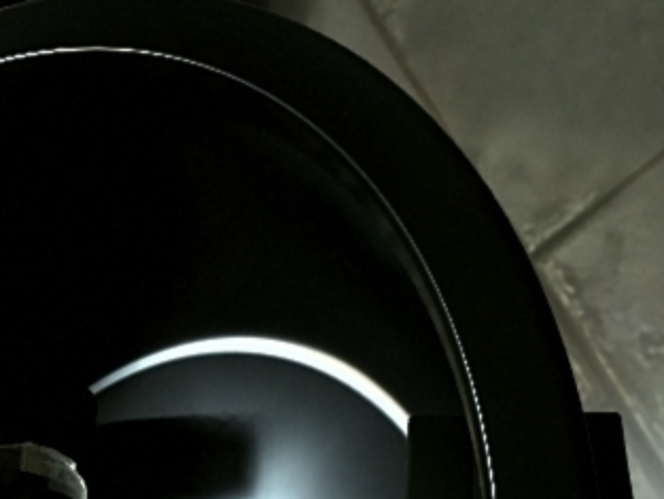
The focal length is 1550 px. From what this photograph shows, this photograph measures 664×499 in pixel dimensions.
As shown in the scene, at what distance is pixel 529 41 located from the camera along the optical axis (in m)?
1.376

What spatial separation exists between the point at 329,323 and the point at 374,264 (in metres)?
0.019

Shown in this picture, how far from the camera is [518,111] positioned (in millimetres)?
1362

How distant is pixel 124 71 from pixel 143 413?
0.067 metres

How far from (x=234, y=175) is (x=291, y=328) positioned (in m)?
0.028

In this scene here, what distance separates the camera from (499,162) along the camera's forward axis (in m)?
1.358

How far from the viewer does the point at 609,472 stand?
16.3cm

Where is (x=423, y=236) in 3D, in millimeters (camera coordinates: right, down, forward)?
(10, -1, 174)

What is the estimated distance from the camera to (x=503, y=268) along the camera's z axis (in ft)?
0.551

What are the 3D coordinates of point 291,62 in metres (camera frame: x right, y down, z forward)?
(-0.005, -0.023, 0.194)

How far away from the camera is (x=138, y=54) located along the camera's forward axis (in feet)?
0.686

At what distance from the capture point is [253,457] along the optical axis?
242 mm

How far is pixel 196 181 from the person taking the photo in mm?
239

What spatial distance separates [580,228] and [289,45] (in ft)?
3.683

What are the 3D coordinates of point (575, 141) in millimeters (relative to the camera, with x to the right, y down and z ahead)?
(209, -93, 1323)

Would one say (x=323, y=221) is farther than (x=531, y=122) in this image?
No

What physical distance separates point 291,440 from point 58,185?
0.054 meters

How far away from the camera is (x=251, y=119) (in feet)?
0.659

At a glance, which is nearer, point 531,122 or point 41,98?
point 41,98

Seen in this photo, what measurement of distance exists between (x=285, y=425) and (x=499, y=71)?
1.169 m
